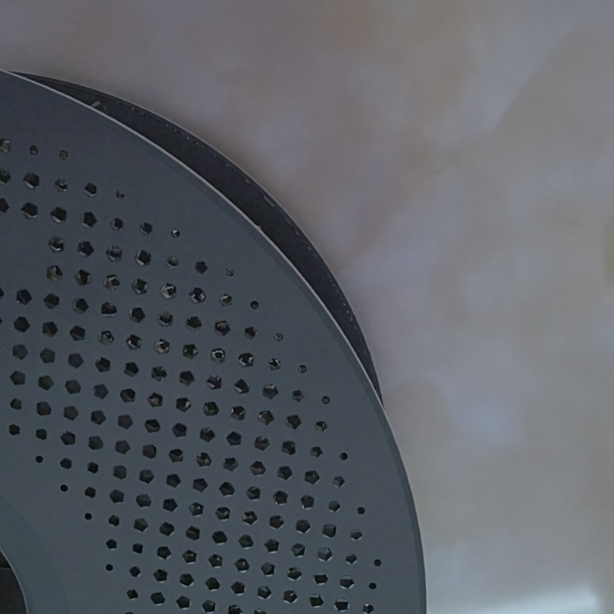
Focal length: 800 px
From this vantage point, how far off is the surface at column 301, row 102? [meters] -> Approximately 0.186 m
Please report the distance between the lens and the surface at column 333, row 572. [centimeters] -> Approximately 13.7 cm
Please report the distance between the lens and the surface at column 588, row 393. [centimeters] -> Approximately 20.1 cm
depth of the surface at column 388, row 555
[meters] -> Approximately 0.136 m
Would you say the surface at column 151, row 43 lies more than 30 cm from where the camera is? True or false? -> False
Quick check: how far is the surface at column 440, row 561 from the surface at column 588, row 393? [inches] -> Approximately 2.3 in
